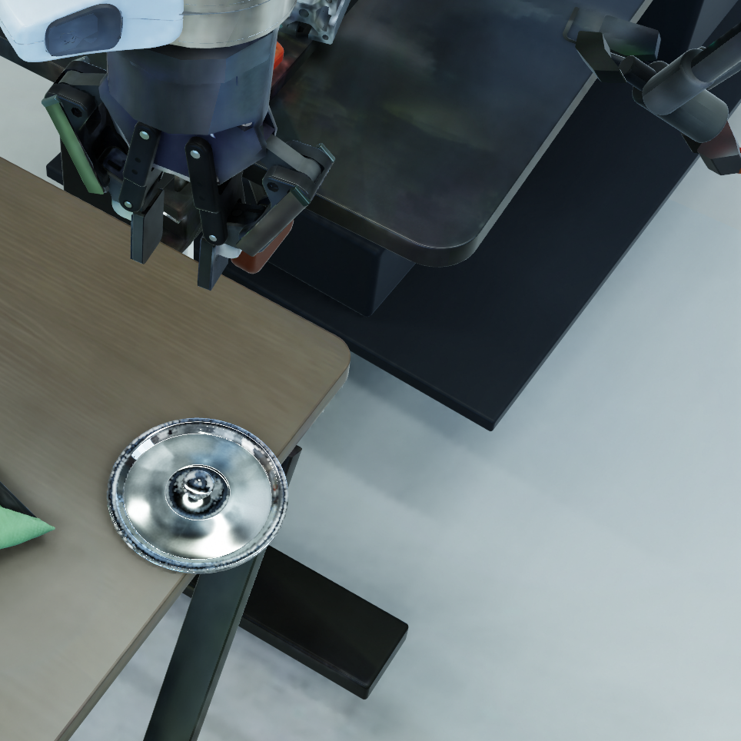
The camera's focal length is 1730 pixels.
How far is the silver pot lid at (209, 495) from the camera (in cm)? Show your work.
Actual size ≈ 9.8 cm
Edges: (107, 495), (288, 495)
Size in pixels = 288 - 107 = 181 px
Depth = focal length · actual size / size in pixels = 1730 · 9.8 / 181 = 93.7 cm
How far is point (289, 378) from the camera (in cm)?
99.1
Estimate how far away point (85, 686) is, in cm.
87.1
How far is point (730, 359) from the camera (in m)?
1.919
